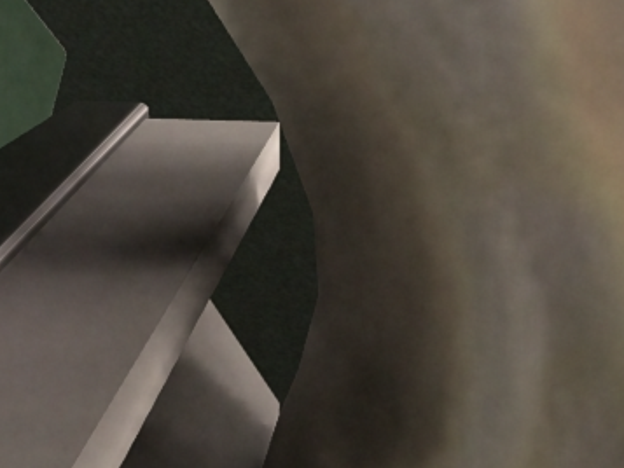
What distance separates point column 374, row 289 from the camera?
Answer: About 9.2 cm from the camera.
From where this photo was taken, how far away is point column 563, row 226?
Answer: It's 8.5 cm away.
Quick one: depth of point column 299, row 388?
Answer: 10.4 cm or so.
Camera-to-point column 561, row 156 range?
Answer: 8.4 cm, roughly.
